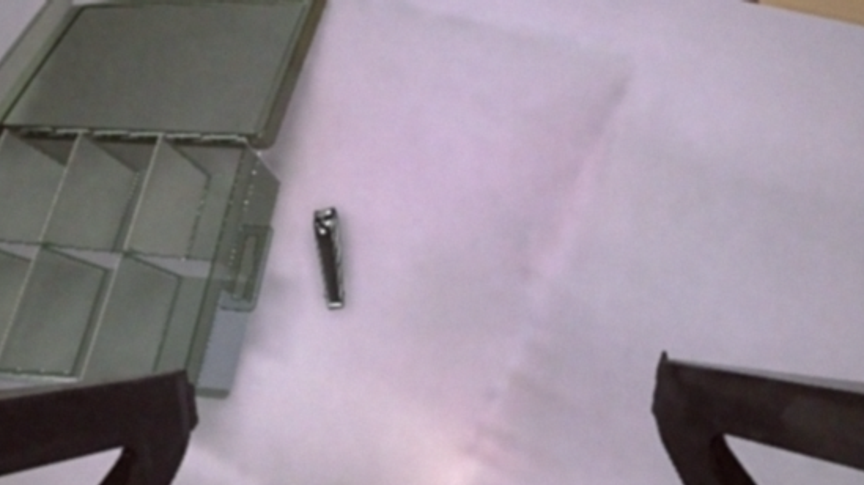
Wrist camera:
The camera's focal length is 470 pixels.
Question: For alignment with the nail clipper, what lateral step should the arm take?
A. 5 centimetres to the right B. 5 centimetres to the left
Answer: B

Question: tool tip to the spot at pixel (320,262), distance please
A. 28 centimetres B. 16 centimetres
Answer: B

Question: Is the nail clipper beyond where the jaws end up after a 30 centimetres advance along their pointing direction?
A. No B. Yes
Answer: A

